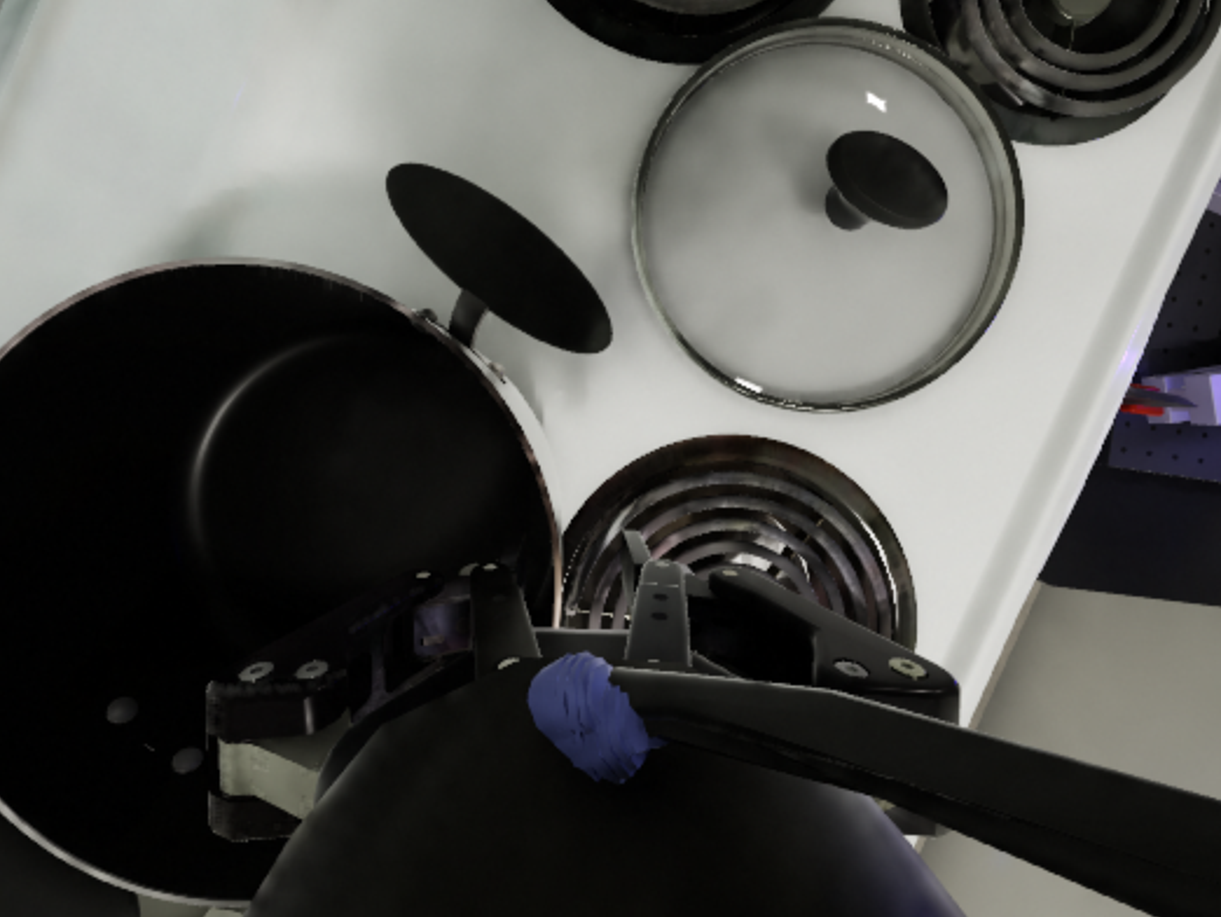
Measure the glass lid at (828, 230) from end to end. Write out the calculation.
True span ≈ 23.2 cm
Endpoints: (828, 16), (828, 414)
Apparent span = 414 - 16 = 398 px
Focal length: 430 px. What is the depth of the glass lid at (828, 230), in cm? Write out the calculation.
Depth = focal length * true span / apparent span = 430 * 23.2 / 398 = 25.1 cm
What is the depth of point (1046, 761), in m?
0.020
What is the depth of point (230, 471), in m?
0.251
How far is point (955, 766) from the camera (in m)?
0.022
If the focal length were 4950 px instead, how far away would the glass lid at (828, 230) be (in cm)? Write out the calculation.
Depth = focal length * true span / apparent span = 4950 * 23.2 / 398 = 288.5 cm
